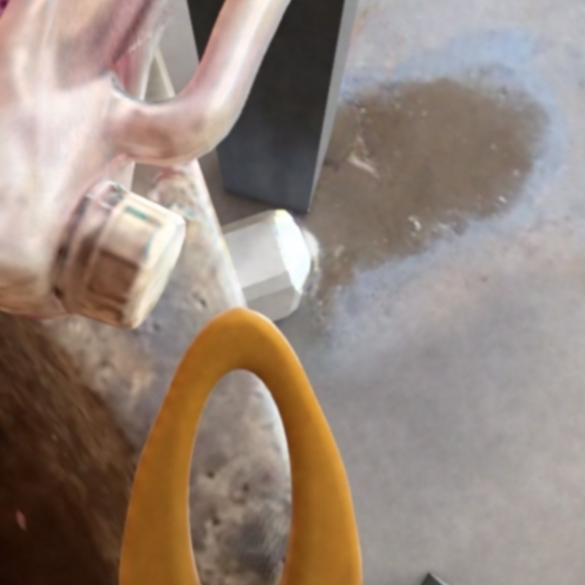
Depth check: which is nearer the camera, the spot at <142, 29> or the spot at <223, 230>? spot at <142, 29>
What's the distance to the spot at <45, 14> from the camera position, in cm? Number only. 21.9
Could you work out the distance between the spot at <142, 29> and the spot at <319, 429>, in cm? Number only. 21.6
